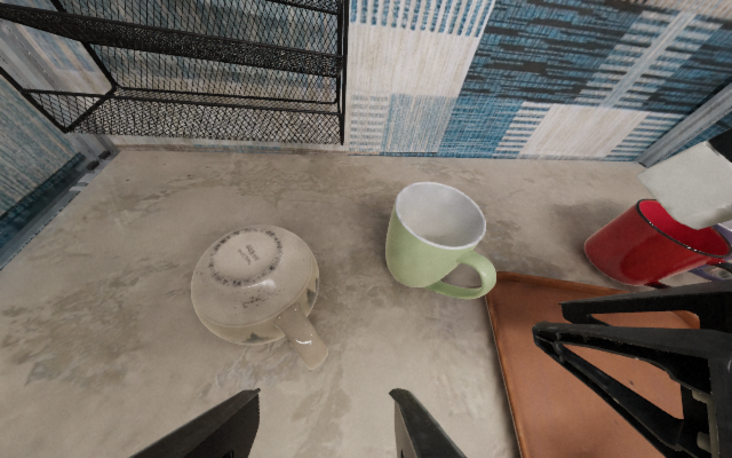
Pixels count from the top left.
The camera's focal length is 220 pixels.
Query: Is 0.2 metres more than the distance from the fingertips to the light green mug at (420, 250)? (yes/no)
Result: Yes
Query: how much to move the arm left or right and up or down so it lines up with the spot at (244, 192)
Report lengths in m.
Result: left by 0.173, up by 0.094
Query: Please say distance from gripper finger tip until the black wire mesh shelf at (29, 15). Report lengths in m. Number only.
Result: 0.384
Query: My hand camera: how far up or down to the beige mug at (237, 292) from my aim? Report lengths in m.
Result: up by 0.008
Query: Determine the axial distance between the fingertips and the beige mug at (237, 292). Report lengths in m. Number only.
Result: 0.082
Query: Which way should you move, and how far in each direction, so you point directly at the spot at (284, 203)? Report lengths in m.
Result: left by 0.111, up by 0.079
